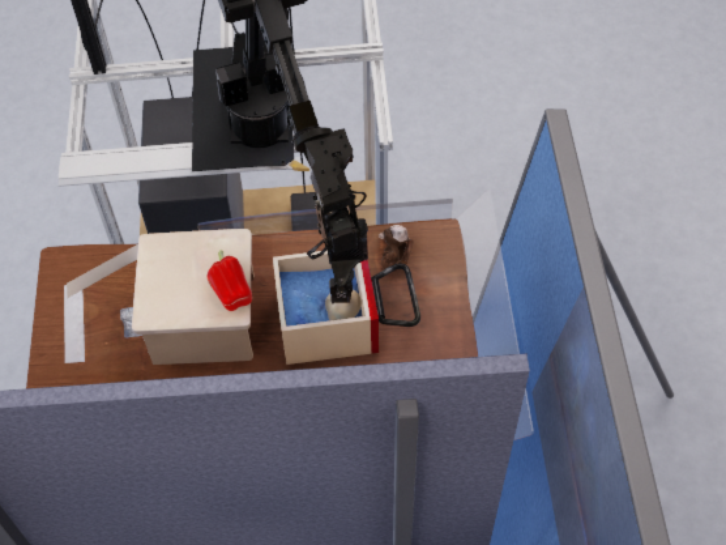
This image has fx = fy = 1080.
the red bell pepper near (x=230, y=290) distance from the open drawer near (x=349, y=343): 0.2m
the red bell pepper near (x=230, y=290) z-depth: 1.3m
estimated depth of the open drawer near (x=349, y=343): 1.4m
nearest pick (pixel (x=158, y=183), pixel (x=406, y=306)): pixel (x=406, y=306)
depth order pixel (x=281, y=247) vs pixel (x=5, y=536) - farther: pixel (x=281, y=247)
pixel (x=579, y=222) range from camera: 1.4m
